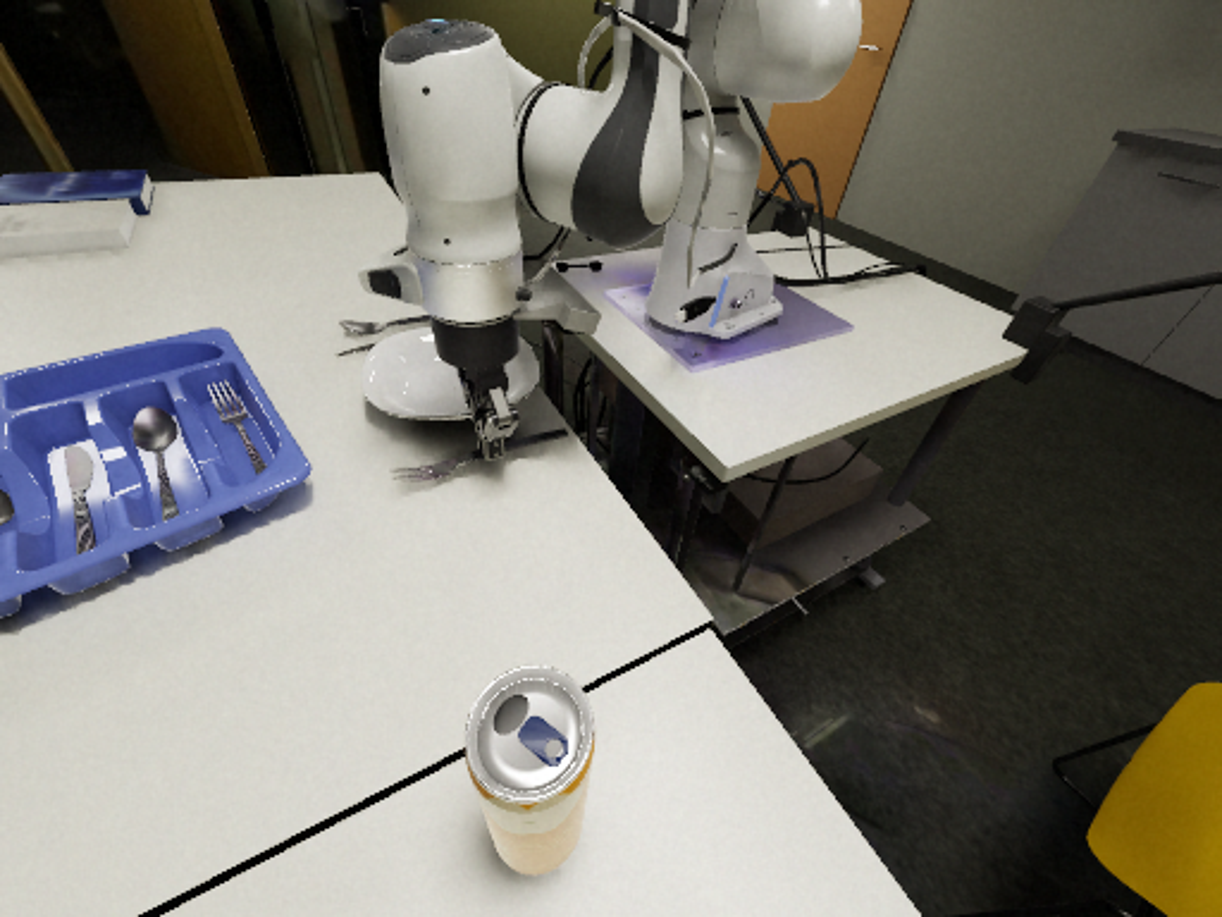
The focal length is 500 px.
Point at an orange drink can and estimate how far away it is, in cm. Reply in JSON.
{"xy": [523, 755], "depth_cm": 21.3}
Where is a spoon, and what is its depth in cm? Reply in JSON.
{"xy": [153, 421], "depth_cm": 55.6}
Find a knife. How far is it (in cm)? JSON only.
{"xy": [82, 485], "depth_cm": 48.8}
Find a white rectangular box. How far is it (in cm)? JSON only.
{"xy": [113, 225], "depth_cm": 88.8}
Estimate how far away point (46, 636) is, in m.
0.39
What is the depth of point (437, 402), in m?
0.63
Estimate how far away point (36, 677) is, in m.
0.36
